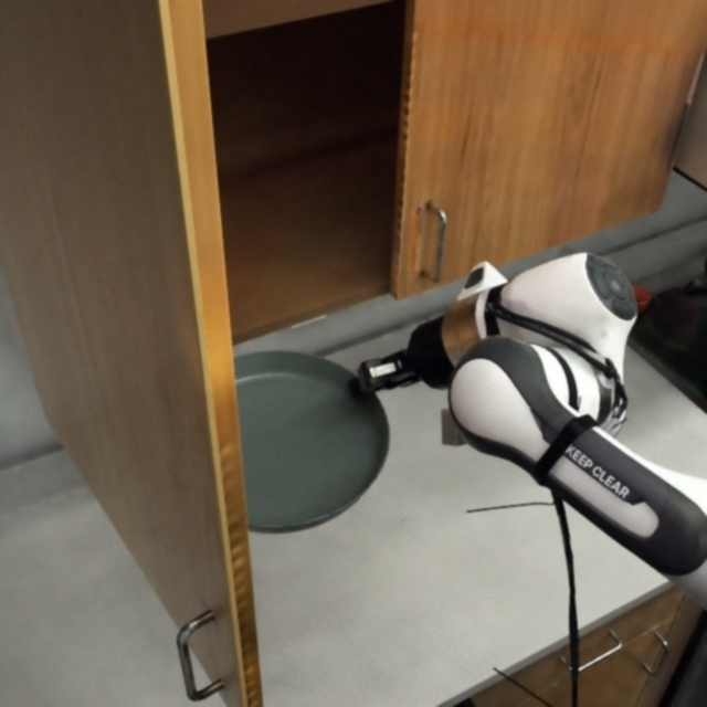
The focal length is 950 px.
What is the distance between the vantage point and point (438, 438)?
1.72m

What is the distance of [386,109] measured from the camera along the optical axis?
4.790 feet

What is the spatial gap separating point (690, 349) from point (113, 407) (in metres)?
1.45

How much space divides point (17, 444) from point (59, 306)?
830mm

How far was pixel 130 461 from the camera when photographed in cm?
75.2

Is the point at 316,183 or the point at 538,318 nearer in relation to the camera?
the point at 538,318

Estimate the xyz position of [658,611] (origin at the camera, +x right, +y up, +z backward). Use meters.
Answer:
(0.523, -0.441, -1.625)

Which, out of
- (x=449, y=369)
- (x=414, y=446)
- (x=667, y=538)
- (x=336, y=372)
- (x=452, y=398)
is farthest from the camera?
(x=414, y=446)

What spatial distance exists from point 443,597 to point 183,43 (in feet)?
3.97

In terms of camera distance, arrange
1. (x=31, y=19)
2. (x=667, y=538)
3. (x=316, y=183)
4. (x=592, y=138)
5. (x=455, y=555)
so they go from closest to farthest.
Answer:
1. (x=31, y=19)
2. (x=667, y=538)
3. (x=592, y=138)
4. (x=316, y=183)
5. (x=455, y=555)

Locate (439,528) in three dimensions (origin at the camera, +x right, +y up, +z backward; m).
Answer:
(0.141, -0.289, -1.566)

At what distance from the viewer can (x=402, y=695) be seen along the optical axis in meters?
1.35

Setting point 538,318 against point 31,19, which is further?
point 538,318

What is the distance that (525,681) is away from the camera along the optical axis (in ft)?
4.96

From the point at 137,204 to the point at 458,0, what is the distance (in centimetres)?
60.9

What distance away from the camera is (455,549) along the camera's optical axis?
1535mm

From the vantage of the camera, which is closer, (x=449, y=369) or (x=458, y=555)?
(x=449, y=369)

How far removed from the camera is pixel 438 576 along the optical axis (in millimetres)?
1497

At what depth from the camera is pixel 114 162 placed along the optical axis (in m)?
0.50

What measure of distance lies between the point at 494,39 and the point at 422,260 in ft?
0.93

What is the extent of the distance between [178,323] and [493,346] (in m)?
0.36

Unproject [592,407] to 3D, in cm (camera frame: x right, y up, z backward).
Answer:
(20.9, -4.7, -82.9)

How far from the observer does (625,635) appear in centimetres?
161.7
